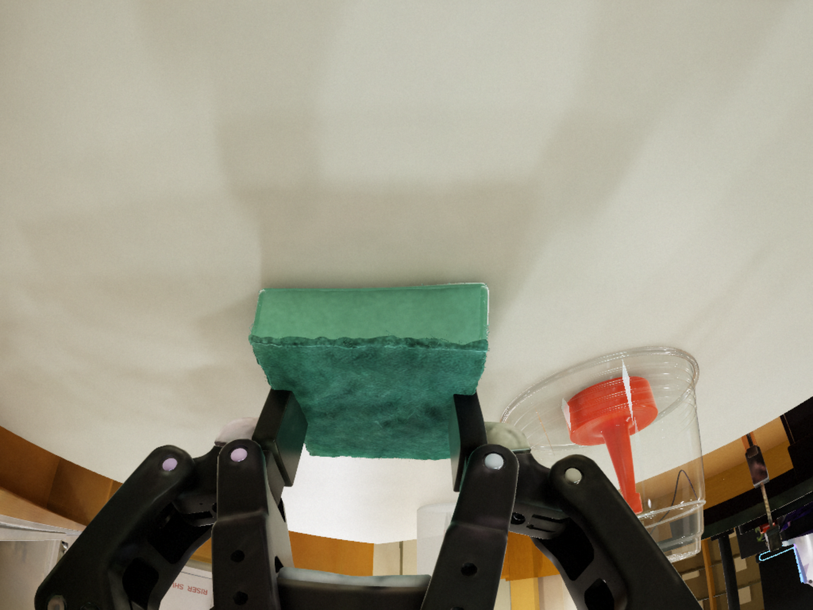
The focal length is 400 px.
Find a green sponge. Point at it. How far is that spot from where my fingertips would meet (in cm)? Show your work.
Where the fingertips would meet: at (376, 378), depth ≈ 13.3 cm
Green sponge: at (358, 357), depth ≈ 9.7 cm
Forward = object depth - fingertip depth = 9.7 - 13.3 = -3.6 cm
Right of the fingertips ≈ -0.2 cm
Down from the fingertips ≈ -1.2 cm
Total distance = sqrt(forward^2 + right^2 + down^2) = sqrt((-3.6)^2 + (-0.2)^2 + (-1.2)^2) = 3.8 cm
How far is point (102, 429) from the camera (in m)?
0.212
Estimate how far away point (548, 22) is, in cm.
5.3
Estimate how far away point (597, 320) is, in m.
0.115
